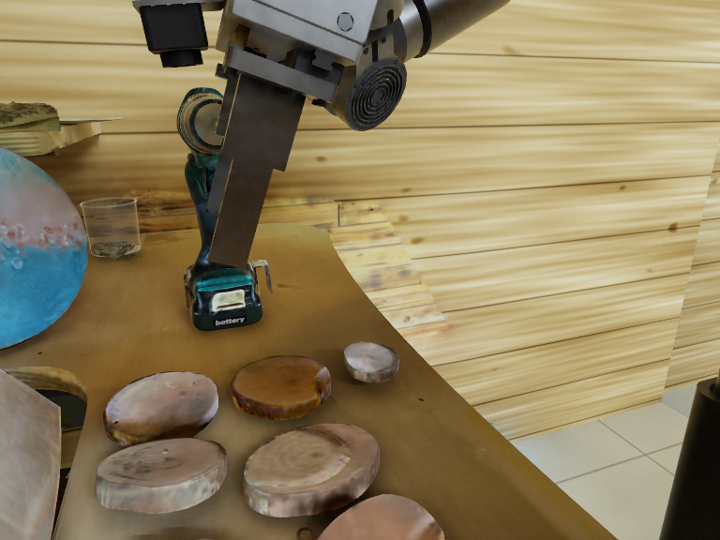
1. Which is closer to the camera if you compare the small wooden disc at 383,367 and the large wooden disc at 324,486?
the large wooden disc
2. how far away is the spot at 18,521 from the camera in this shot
217mm
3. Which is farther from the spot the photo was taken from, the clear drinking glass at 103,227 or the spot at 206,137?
the clear drinking glass at 103,227
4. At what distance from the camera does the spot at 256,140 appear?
184mm
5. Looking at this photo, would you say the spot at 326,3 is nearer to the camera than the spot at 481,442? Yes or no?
yes
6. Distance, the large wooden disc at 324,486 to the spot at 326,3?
209mm
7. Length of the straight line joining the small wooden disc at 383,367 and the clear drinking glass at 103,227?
485mm
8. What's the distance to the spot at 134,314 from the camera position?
483mm
